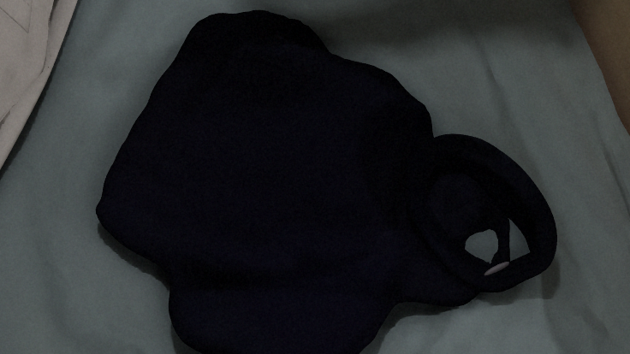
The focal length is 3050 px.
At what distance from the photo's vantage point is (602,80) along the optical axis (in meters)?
1.883

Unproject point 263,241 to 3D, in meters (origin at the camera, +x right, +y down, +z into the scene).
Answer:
(-0.030, 0.037, 1.745)

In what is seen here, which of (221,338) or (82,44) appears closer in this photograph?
(221,338)

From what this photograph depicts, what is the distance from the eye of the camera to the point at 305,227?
175.4 centimetres

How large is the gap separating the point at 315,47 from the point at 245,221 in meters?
0.136

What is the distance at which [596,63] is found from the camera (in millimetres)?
1887

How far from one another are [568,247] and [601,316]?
0.046m

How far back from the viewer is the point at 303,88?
5.916ft

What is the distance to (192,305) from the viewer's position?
1.719 m

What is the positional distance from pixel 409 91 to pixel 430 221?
0.105 metres

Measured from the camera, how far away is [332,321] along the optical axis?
5.678 ft

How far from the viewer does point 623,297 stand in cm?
183.0

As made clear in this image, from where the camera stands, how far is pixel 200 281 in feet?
5.697

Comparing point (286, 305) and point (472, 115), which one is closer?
point (286, 305)

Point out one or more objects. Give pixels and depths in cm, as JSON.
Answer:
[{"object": "dark navy garment", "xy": [305, 179], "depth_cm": 177.2}]

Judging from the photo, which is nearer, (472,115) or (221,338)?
(221,338)

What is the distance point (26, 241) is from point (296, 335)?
16.7 cm

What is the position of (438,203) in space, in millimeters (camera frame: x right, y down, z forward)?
(72, 16, 1786)
